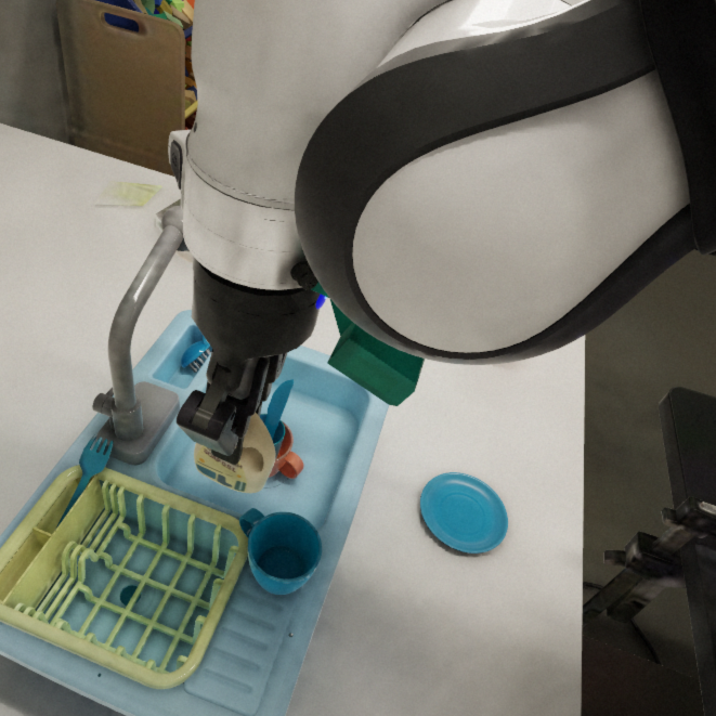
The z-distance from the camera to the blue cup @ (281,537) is 51.8 cm.
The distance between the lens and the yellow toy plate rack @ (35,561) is 47.1 cm.
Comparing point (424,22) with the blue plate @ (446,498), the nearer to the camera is point (424,22).
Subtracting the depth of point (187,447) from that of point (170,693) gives -20.4 cm.
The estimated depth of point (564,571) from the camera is 68.2 cm.
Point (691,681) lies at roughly 110.6 cm from the camera.
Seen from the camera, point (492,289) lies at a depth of 15.9 cm.
